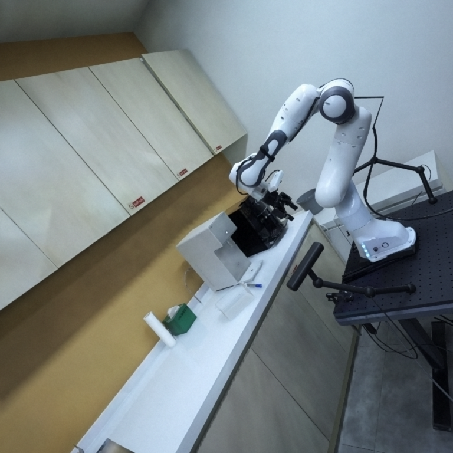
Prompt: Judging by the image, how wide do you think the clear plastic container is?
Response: 0.5 feet

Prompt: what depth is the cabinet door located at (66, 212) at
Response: 4.0 feet

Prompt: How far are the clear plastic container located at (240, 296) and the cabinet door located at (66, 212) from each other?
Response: 2.8 feet

